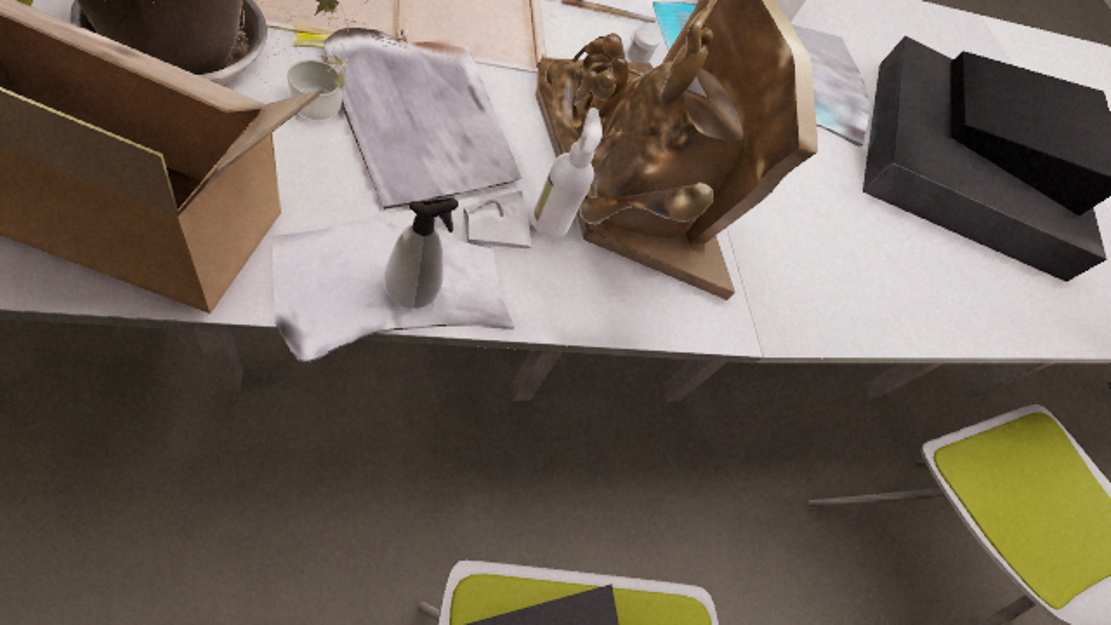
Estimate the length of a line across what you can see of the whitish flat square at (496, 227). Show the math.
Actual size ≈ 8.0 cm
Endpoints: (493, 198), (499, 246)
Size in pixels = √((499 - 493)² + (246 - 198)²) = 48 px
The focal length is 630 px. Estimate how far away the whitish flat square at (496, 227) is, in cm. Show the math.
Depth = focal length × actual size / size in pixels = 630 × 8.0 / 48 = 105.0 cm
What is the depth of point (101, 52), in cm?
67.8
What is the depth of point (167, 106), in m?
0.823
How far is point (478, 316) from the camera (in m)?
0.961
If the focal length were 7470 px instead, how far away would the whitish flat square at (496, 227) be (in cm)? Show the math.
Depth = focal length × actual size / size in pixels = 7470 × 8.0 / 48 = 1245.0 cm
